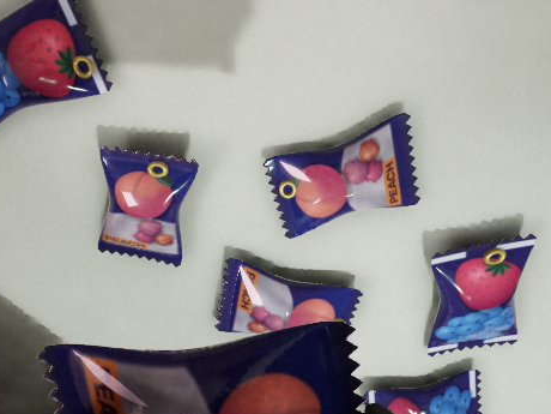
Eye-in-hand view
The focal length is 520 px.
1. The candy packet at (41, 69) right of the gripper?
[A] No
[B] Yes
A
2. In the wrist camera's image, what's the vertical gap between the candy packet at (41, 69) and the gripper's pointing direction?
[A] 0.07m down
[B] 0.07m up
B
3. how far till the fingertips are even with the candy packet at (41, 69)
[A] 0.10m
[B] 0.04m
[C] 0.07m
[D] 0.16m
A
